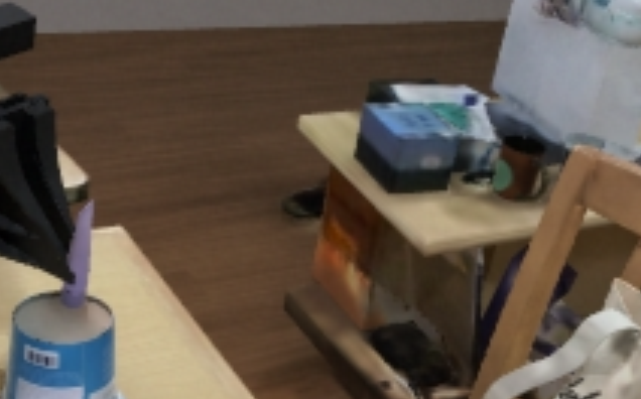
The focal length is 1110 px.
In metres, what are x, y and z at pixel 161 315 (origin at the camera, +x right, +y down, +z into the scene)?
(-0.140, 0.103, 0.978)

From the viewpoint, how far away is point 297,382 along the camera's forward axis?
2.180 m

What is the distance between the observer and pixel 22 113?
2.601 feet

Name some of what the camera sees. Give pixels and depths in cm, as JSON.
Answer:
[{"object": "dark brown mug", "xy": [521, 164], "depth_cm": 196.5}, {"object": "white paper bag", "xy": [572, 74], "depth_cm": 222.9}]

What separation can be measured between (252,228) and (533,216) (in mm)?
902

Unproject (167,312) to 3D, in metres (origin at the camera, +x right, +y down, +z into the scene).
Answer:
(-0.135, 0.101, 0.984)

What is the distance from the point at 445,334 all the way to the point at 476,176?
0.351m

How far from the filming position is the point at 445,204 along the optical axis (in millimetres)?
1961

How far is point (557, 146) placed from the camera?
2.252 m

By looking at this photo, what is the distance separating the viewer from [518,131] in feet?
7.508

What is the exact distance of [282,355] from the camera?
7.394 ft

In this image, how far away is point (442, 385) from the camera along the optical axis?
7.061 ft

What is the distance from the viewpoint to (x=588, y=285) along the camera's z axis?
7.910 ft
